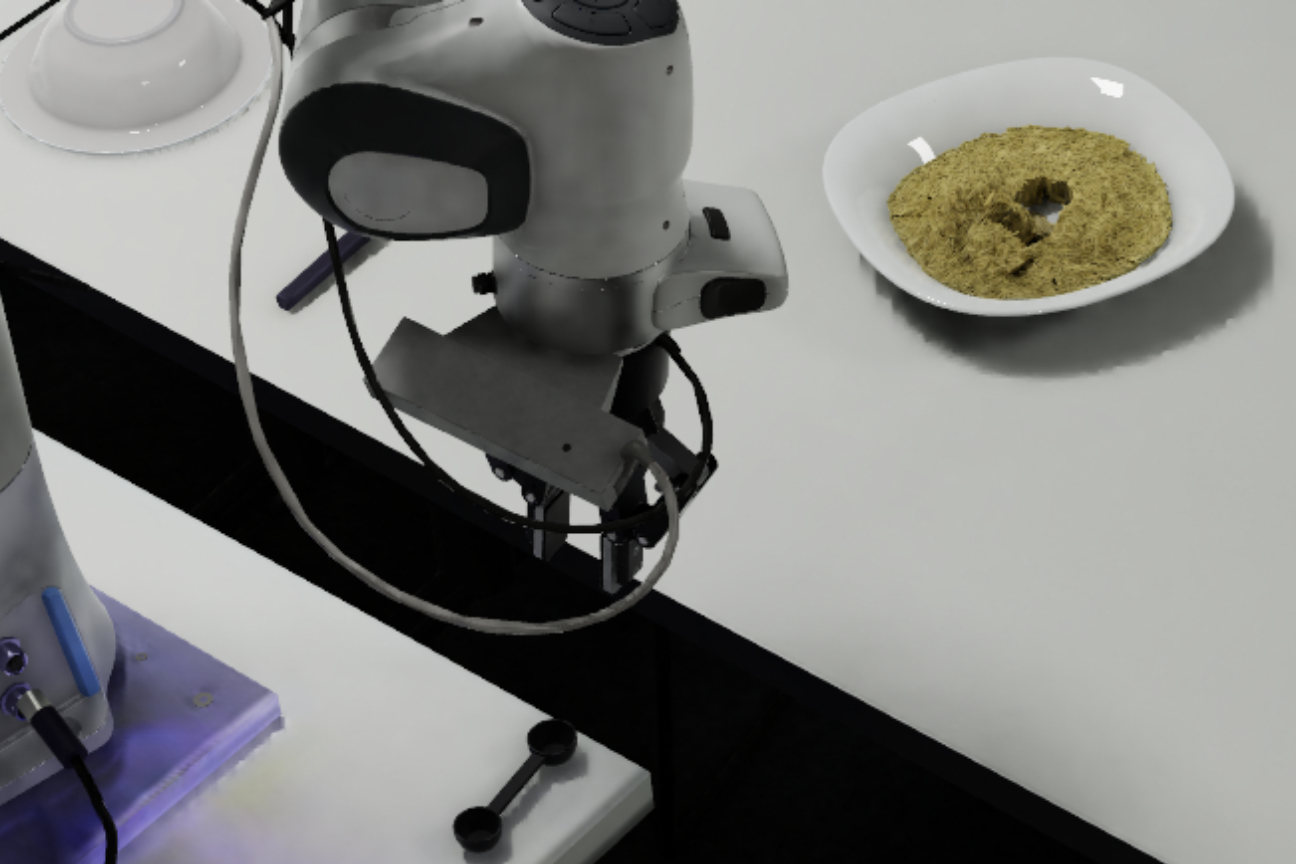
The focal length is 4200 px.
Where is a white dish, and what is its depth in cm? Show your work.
Pixel: (857, 152)
Opposite edges: (850, 238), (1210, 135)
Span in pixels = √((1210 - 850)² + (238 - 135)²) = 374 px
Physical span ≈ 21.1 cm
Distance from the camera = focal length × physical span / span in pixels = 4200 × 21.1 / 374 = 237.0 cm
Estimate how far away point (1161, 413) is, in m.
2.195
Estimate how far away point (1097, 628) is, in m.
2.083
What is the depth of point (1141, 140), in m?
2.328
